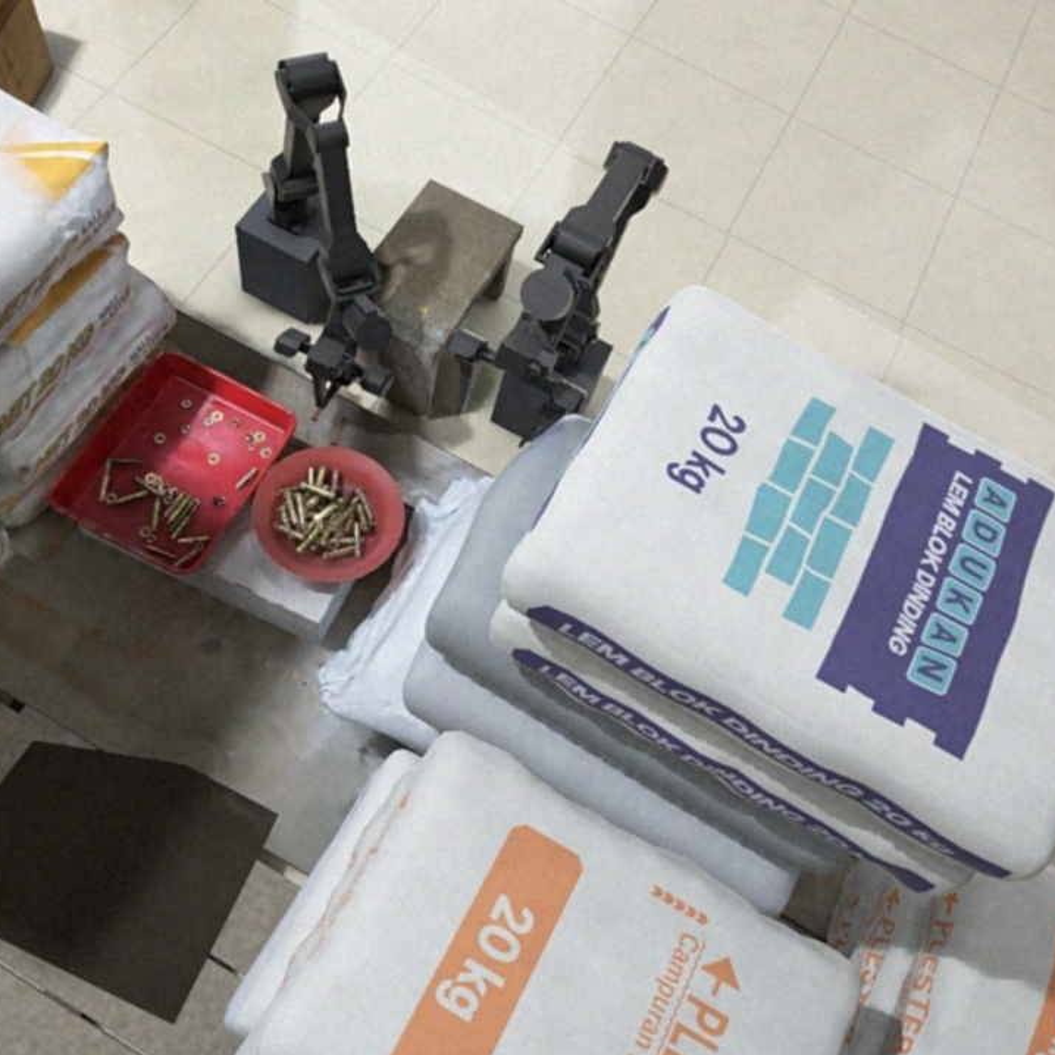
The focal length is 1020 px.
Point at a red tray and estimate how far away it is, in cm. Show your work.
Location: (138, 420)
Opposite edges: (107, 414), (240, 508)
Size in pixels = sqrt((240 - 107)^2 + (508 - 414)^2) = 163 px
Real size: about 24.6 cm
Depth = focal length * real size / size in pixels = 1020 * 24.6 / 163 = 153.9 cm
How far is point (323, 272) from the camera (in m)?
1.507
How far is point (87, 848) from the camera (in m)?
1.394
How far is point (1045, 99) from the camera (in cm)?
243.4
